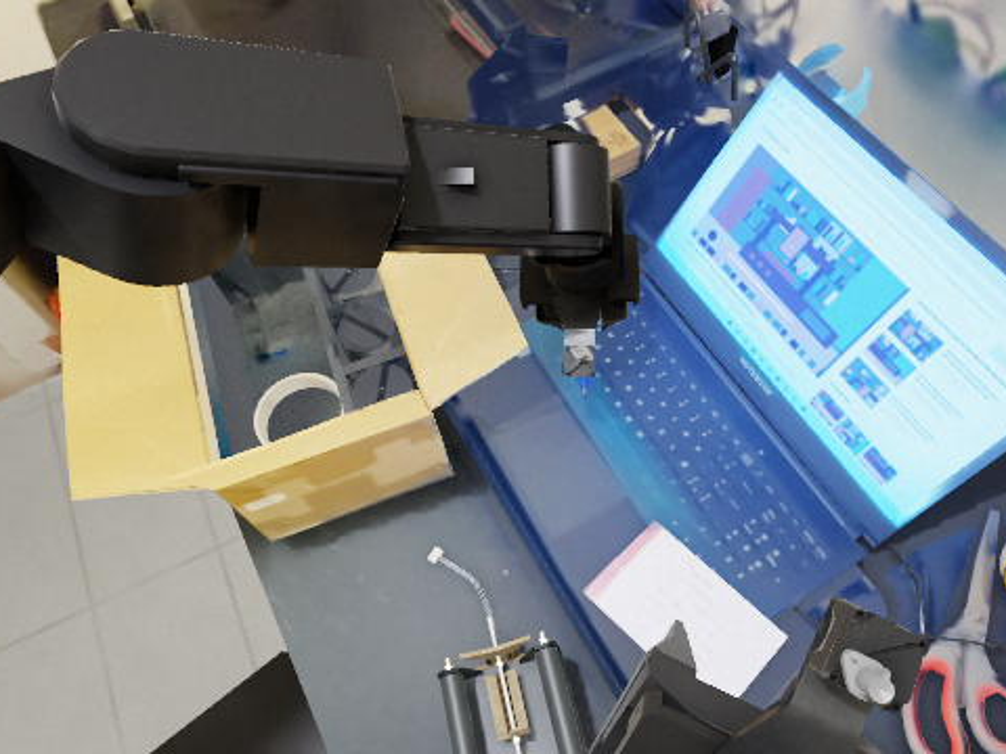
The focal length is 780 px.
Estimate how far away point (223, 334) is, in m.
0.743
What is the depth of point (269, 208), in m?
0.416
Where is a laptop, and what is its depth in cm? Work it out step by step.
Position in the image: (856, 388)
Edges: (526, 530), (959, 210)
Apparent size = sqrt((959 - 526)**2 + (530 - 210)**2) = 538 px
Actual size ~ 42.8 cm
Distance from the camera = focal length * actual size / apparent size = 780 * 42.8 / 538 = 62.1 cm
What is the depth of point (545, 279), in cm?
67.0
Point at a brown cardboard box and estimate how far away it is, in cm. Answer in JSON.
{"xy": [130, 384], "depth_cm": 61.5}
